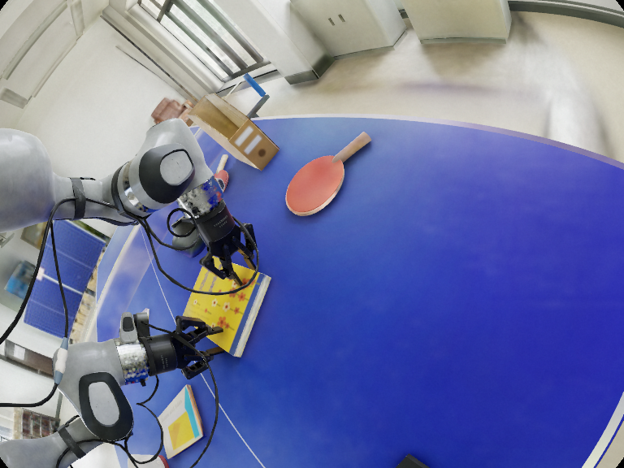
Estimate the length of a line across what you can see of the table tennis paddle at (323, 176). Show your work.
Actual size: about 24.6 cm
Edge pixels: (290, 210), (366, 134)
Size in pixels = sqrt((366 - 290)^2 + (210 - 134)^2) = 107 px
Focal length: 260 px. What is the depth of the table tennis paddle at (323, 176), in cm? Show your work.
Depth = focal length * actual size / size in pixels = 260 * 24.6 / 107 = 59.8 cm
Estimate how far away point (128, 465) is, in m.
0.396
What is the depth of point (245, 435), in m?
0.395
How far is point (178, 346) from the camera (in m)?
0.435
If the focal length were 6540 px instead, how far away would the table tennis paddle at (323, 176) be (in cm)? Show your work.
Depth = focal length * actual size / size in pixels = 6540 * 24.6 / 107 = 1503.6 cm
